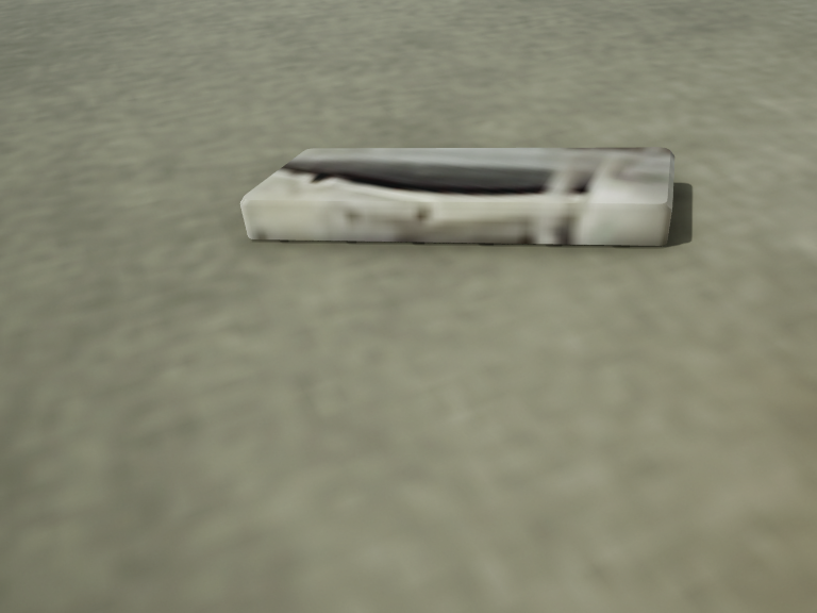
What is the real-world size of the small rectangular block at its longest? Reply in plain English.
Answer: Along its longest axis, the small rectangular block measures 9.2 cm.
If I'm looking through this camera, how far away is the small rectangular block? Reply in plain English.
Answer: The camera is separated from the small rectangular block by 17.2 cm.
